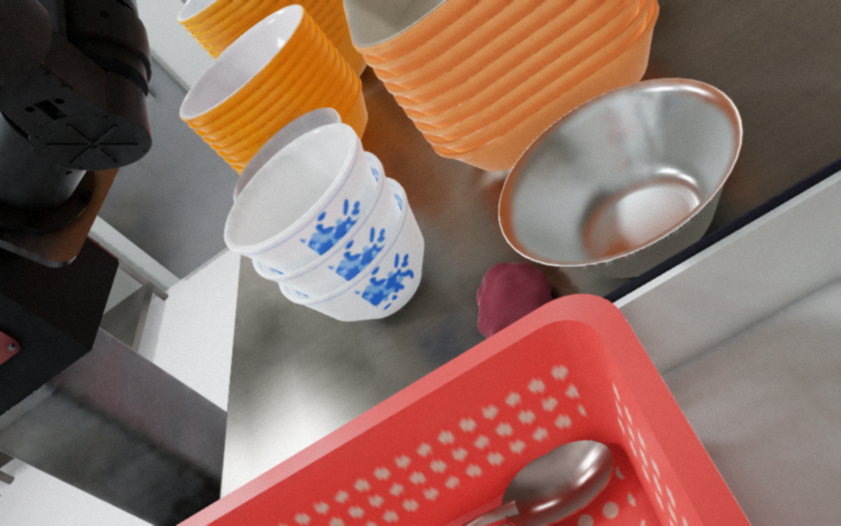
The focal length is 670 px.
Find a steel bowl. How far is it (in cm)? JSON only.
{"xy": [631, 155], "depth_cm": 41.9}
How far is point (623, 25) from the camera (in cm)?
41.3
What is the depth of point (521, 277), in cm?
40.4
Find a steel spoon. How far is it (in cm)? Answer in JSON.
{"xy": [526, 503], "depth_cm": 31.4}
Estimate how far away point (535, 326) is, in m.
0.296
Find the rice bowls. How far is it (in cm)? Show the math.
Position in the image: (303, 199)
Opposite edges: (266, 163), (405, 303)
Span in pixels = √((405 - 266)² + (303 - 163)²) = 197 px
Real span ≈ 14.3 cm
Depth = focal length · real span / span in pixels = 670 · 14.3 / 197 = 48.6 cm
